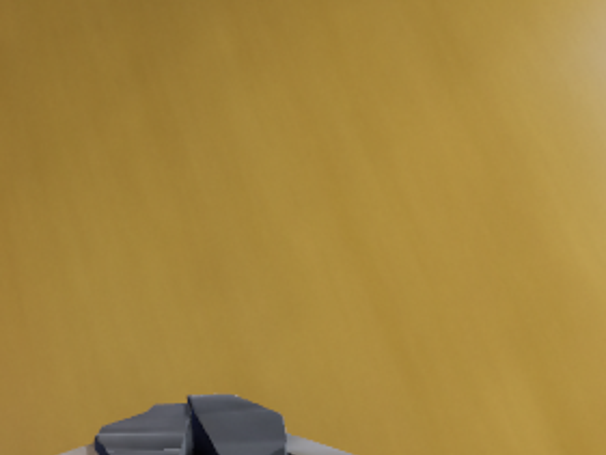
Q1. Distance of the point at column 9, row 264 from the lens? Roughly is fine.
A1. Somewhere near 19 cm.

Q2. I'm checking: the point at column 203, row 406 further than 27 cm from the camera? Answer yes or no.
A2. No.

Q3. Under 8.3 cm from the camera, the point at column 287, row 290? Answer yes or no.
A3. No.

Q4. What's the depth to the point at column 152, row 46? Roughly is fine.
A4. The depth is 22 cm.

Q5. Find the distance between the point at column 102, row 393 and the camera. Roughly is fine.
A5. Approximately 18 cm.

